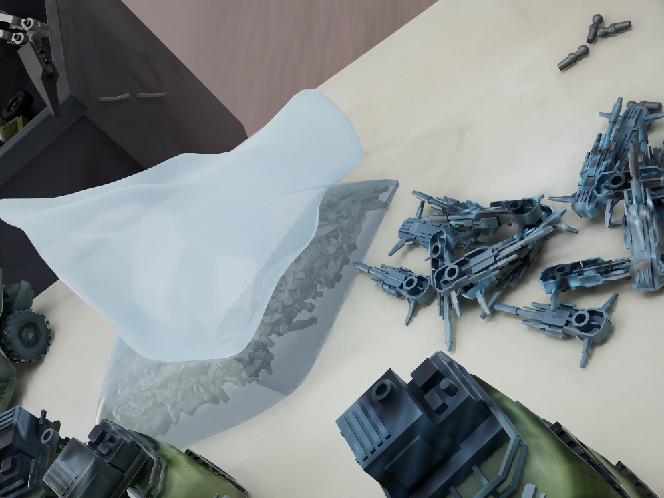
1. Tell me how far into the scene the heaped toy gun @ (x=644, y=160) sits, measured from the camera. Use cm.
62.6 centimetres.
2. Identify the one closer to the camera: pixel (x=0, y=372) or pixel (x=476, y=447).
Pixel (x=476, y=447).
3. Depth check: which is nearer the camera, pixel (x=384, y=413) or pixel (x=208, y=487)?
Pixel (x=384, y=413).
4. What is the distance between the camera and pixel (x=180, y=116) in cm?
133.3 centimetres.
5. how far away is pixel (x=620, y=258) from the camera in this shot
Use cm.
61.7 centimetres.
6. How far away does pixel (x=141, y=455) sit from the point where this was shot in cm?
66.8 centimetres.
